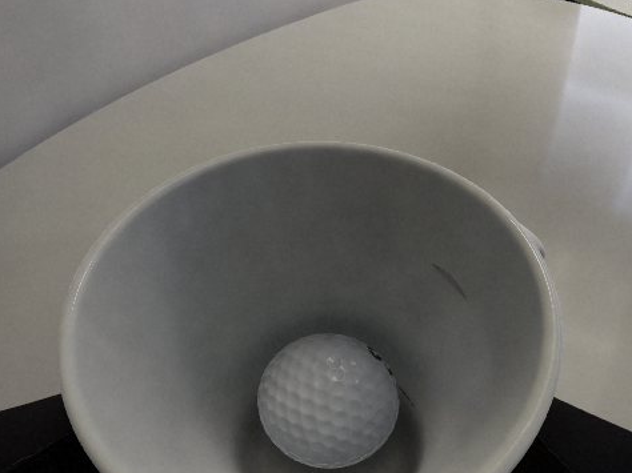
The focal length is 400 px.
**The white golf ball at (334, 419) is how far from the camera? Use a full sentence.**
Looking through the camera, the white golf ball at (334, 419) is about 98 millimeters away.

**I need to know if the spot at pixel (230, 313) is closer than 200 millimeters to the camera. True or false?**
true

**From where this photo was taken, how far away is the spot at pixel (138, 247)? Use a full sentence.**
Measured from the camera, the spot at pixel (138, 247) is 79 millimeters away.

**Tell me the distance between the camera and the spot at pixel (498, 279). Use a full sentence.**
The spot at pixel (498, 279) lies at roughly 72 millimeters from the camera.

**What is the depth value of the spot at pixel (542, 103)? Use a full sentence.**
From the viewpoint of this photo, the spot at pixel (542, 103) is 412 millimeters away.

**Please give distance of the white golf ball at (334, 419) from the spot at pixel (303, 253). Use a full sentence.**
The segment joining the white golf ball at (334, 419) and the spot at pixel (303, 253) has a length of 45 millimeters.

**Not the pixel distance, the real one: how far is the spot at pixel (542, 103) from the spot at pixel (100, 288)? Reply in plain English.**
Straight-line distance, the spot at pixel (542, 103) to the spot at pixel (100, 288): 494 millimeters.

